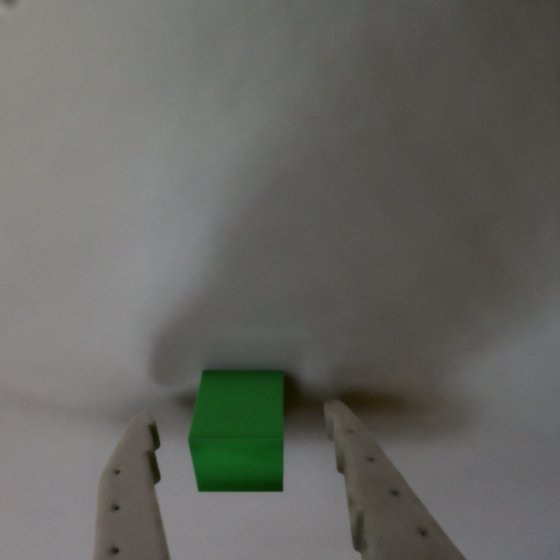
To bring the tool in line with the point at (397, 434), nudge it right.
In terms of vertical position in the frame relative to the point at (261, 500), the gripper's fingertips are further up.
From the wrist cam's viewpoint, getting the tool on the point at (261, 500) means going down.
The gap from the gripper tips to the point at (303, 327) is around 2.7 cm.
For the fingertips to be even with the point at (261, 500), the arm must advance 1.4 cm.
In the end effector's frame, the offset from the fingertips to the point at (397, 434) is 4.4 cm right, 2.3 cm down and 1.0 cm forward.
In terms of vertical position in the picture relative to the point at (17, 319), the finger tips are further down.
